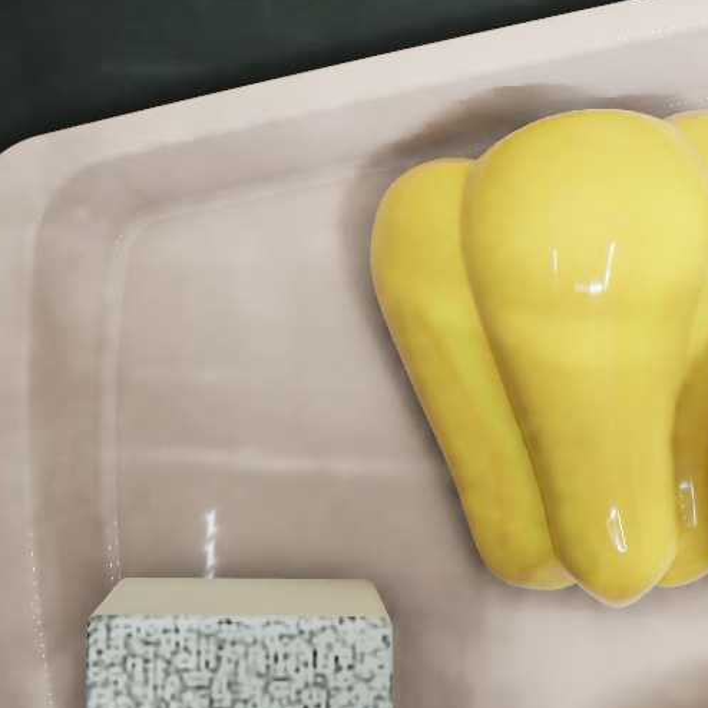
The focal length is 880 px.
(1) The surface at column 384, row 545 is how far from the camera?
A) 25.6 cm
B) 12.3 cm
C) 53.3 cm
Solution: B) 12.3 cm
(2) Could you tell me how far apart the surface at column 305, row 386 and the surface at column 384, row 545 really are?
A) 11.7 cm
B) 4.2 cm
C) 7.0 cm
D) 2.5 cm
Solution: D) 2.5 cm
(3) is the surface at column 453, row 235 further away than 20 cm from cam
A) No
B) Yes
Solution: A) No
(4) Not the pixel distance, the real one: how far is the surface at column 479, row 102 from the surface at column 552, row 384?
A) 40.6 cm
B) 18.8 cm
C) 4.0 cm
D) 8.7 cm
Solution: C) 4.0 cm
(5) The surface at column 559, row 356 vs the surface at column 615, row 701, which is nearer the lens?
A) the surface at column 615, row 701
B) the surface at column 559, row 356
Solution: B) the surface at column 559, row 356
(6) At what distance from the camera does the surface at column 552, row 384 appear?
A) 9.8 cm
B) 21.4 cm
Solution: A) 9.8 cm
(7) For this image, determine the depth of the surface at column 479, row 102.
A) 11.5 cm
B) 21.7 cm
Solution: A) 11.5 cm
